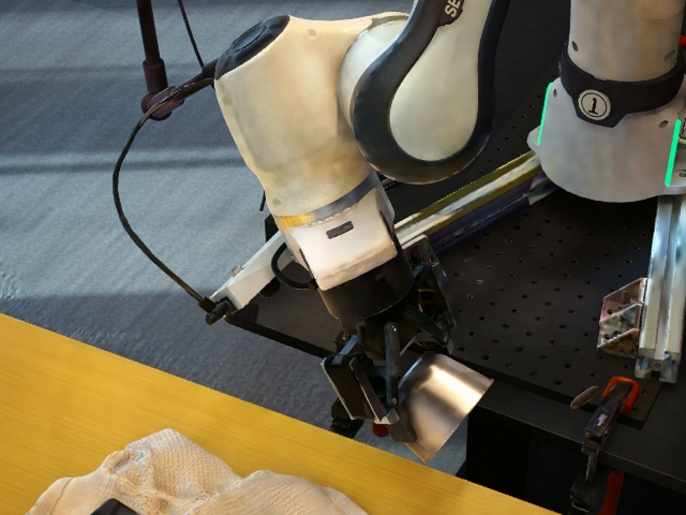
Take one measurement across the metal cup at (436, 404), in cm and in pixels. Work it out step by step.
Physical size ~ 6.1 cm
Endpoints: (403, 376), (460, 423)
Apparent size = sqrt((460 - 403)**2 + (423 - 376)**2) = 74 px
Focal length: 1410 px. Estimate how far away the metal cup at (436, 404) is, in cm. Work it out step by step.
Distance from the camera = focal length * physical size / apparent size = 1410 * 6.1 / 74 = 116.2 cm
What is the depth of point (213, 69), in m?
1.45
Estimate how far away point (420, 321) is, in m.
1.15
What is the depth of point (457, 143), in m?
0.97
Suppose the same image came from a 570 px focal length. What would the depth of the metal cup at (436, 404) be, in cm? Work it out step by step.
Distance from the camera = focal length * physical size / apparent size = 570 * 6.1 / 74 = 47.0 cm
